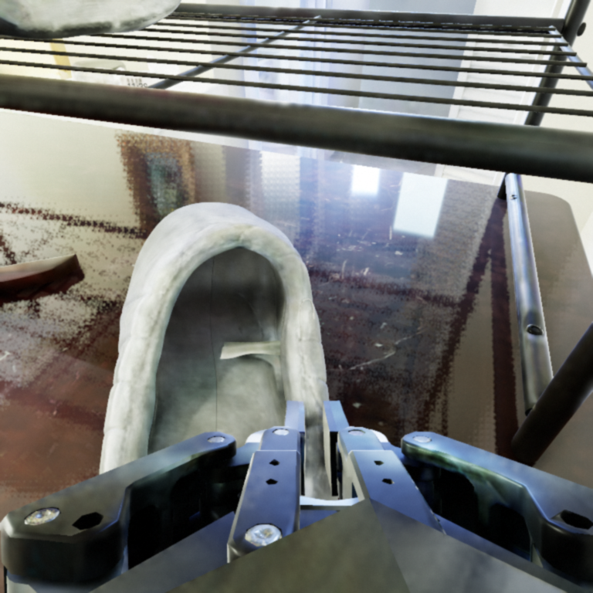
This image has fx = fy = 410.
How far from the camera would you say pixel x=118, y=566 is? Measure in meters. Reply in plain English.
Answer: The range from the camera to pixel x=118, y=566 is 0.079 meters.
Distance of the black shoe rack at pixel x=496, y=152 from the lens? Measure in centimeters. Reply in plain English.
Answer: Seen from the camera, the black shoe rack at pixel x=496, y=152 lies at a depth of 11.9 centimeters.
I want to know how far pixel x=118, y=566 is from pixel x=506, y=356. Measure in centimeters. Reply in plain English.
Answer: distance from pixel x=118, y=566 to pixel x=506, y=356 is roughly 23.8 centimeters
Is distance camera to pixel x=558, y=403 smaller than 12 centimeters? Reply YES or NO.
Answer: NO
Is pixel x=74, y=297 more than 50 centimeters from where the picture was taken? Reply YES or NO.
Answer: NO
